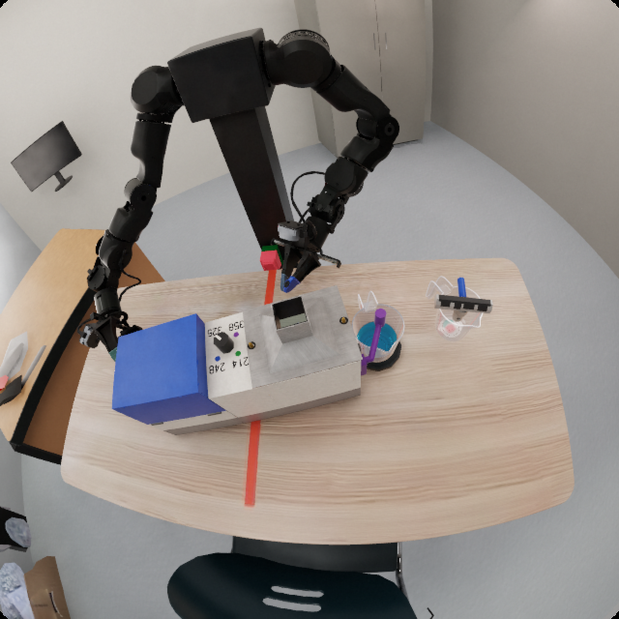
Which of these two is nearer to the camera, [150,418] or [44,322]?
[150,418]

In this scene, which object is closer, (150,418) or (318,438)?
(150,418)

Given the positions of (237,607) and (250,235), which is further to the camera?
(250,235)

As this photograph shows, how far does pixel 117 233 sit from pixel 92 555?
1721mm

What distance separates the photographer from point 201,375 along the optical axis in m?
0.41

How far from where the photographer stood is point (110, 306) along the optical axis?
1.723 feet

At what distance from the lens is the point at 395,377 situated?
550mm

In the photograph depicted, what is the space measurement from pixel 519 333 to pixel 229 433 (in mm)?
652

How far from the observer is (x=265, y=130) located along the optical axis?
0.52m

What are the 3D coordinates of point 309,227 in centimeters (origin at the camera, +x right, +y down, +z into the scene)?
(0.1, -16.5, 58.8)

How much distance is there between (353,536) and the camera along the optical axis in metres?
0.40

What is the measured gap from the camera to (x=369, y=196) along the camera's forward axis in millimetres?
2004

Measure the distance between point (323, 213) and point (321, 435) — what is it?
441 millimetres

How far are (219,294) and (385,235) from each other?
1319 millimetres

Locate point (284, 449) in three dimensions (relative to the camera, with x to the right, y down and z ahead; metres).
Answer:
(-0.045, 0.257, 0.506)

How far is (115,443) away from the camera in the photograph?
544 millimetres

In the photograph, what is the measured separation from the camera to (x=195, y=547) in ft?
3.13
